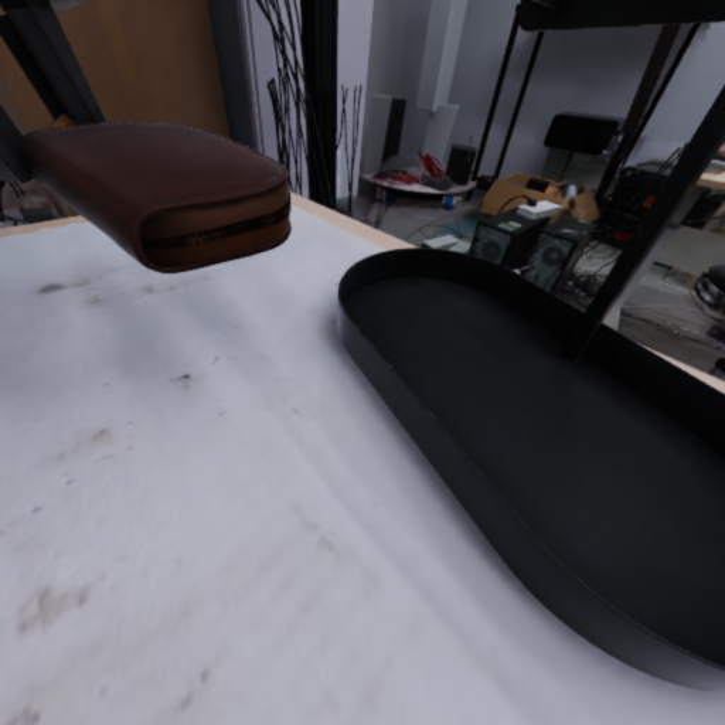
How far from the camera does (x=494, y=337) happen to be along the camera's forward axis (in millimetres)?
247

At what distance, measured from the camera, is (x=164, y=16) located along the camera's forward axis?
1278mm

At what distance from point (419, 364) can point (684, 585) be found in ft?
0.51

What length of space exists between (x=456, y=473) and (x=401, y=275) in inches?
8.06

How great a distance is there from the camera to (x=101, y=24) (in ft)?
3.85

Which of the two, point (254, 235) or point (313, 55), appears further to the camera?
point (313, 55)

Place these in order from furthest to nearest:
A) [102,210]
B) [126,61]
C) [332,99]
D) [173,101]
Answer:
[173,101] → [126,61] → [332,99] → [102,210]

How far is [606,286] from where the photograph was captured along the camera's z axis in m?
0.20

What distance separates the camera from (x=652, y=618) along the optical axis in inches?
4.87

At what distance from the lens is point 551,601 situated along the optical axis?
0.399ft

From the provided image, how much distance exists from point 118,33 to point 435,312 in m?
1.81

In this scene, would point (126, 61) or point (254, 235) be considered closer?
point (254, 235)

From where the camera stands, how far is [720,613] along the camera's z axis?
12.6 cm

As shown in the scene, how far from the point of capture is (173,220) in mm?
117

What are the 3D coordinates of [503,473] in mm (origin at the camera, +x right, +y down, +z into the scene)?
(72, 57, 164)

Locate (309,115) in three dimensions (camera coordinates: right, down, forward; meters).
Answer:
(-0.183, -0.849, 1.110)

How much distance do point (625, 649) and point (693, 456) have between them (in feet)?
0.41
